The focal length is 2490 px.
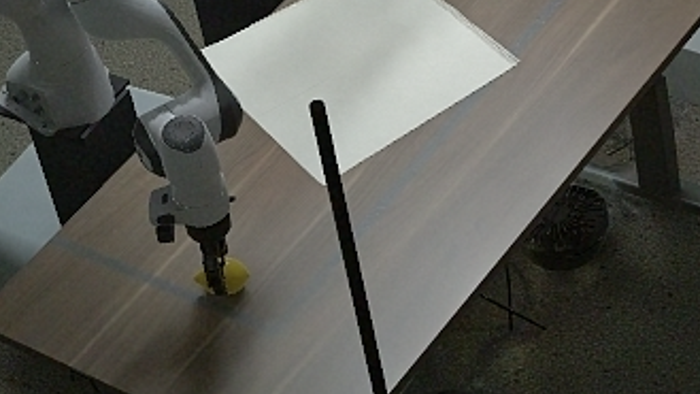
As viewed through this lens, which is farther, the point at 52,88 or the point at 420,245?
the point at 52,88

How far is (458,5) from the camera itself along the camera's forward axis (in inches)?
181.32

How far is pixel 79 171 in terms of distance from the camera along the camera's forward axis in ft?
15.074

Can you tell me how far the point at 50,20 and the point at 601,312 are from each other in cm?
142.7

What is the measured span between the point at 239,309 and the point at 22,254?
1004 mm

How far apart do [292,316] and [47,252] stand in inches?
18.83

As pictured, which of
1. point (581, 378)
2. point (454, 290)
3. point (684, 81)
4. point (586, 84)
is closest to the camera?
point (454, 290)

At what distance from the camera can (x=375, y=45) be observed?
4.558 meters

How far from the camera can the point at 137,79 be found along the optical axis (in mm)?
5904

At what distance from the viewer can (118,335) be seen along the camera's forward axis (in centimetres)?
414.9

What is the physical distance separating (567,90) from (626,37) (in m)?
0.169

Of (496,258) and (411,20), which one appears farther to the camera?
(411,20)

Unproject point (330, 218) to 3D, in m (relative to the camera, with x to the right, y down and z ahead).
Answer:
(-0.033, 0.036, 4.265)

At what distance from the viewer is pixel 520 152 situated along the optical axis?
4308 mm

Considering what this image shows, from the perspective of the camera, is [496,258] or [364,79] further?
[364,79]

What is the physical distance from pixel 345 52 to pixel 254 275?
558 mm

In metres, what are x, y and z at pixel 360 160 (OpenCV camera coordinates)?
(0.019, -0.063, 4.351)

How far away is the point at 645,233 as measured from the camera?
5304 millimetres

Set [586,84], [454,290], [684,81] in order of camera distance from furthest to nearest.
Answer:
[684,81] > [586,84] > [454,290]

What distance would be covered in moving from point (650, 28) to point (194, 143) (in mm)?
994

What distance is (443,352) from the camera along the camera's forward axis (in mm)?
5155

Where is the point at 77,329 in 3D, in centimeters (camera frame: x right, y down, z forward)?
(-45.4, 22.0, 417.3)

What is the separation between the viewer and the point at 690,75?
5494mm
